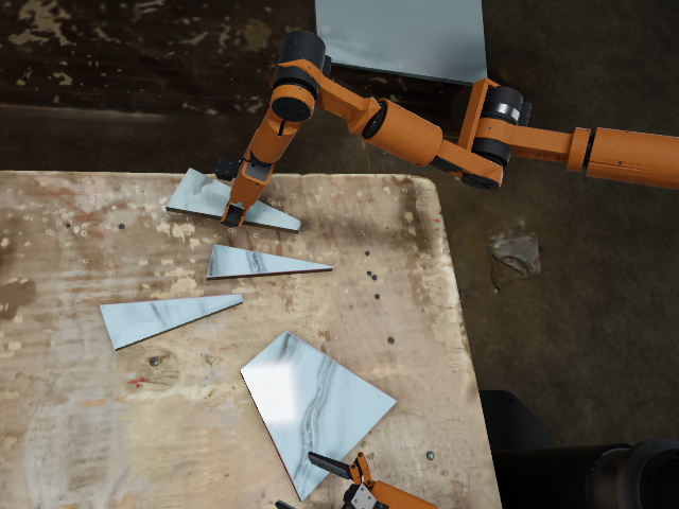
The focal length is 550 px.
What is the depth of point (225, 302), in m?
0.905
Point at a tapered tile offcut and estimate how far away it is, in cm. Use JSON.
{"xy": [158, 314], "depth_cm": 87.5}
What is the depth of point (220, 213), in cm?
91.7
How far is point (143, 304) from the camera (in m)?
0.875
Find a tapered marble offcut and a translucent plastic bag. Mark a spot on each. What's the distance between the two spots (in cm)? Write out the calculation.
Tapered marble offcut: pixel (231, 258), depth ≈ 93.4 cm
Translucent plastic bag: pixel (516, 252), depth ≈ 210.6 cm
Gap across the image ≈ 85.6 cm
Depth gap = 210.6 - 93.4 = 117.2 cm
Total distance = √(gap across the image² + depth gap²) = √(85.6² + 117.2²) = 145.1 cm
